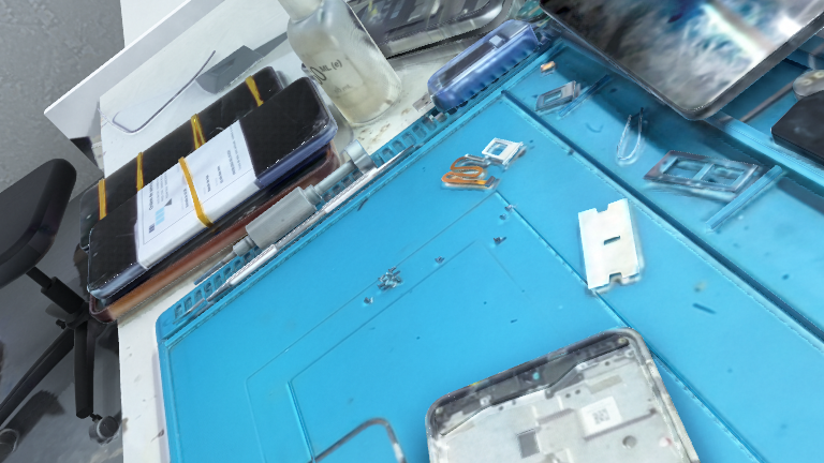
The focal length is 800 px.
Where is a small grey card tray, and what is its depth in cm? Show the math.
Location: (567, 91)
Endpoints: (535, 104), (573, 89)
Span in pixels = sqrt((573 - 535)^2 + (104 - 89)^2) = 41 px
True span ≈ 1.9 cm
Distance = focal length * true span / span in pixels = 800 * 1.9 / 41 = 37.1 cm
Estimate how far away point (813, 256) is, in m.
0.25
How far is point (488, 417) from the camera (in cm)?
25.9
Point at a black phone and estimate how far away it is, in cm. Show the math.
Location: (112, 247)
Endpoints: (88, 270), (324, 100)
Span in pixels = sqrt((324 - 88)^2 + (270 - 100)^2) = 291 px
True span ≈ 16.9 cm
Distance = focal length * true span / span in pixels = 800 * 16.9 / 291 = 46.5 cm
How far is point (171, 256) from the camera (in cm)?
45.6
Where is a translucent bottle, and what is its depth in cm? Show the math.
Location: (342, 43)
Endpoints: (309, 71), (367, 32)
Span in pixels = sqrt((367 - 309)^2 + (71 - 32)^2) = 70 px
True span ≈ 3.9 cm
Distance = focal length * true span / span in pixels = 800 * 3.9 / 70 = 44.6 cm
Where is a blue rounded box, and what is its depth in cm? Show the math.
Location: (457, 88)
Endpoints: (416, 110), (531, 27)
Span in pixels = sqrt((531 - 416)^2 + (110 - 27)^2) = 142 px
True span ≈ 7.1 cm
Distance = focal length * true span / span in pixels = 800 * 7.1 / 142 = 40.0 cm
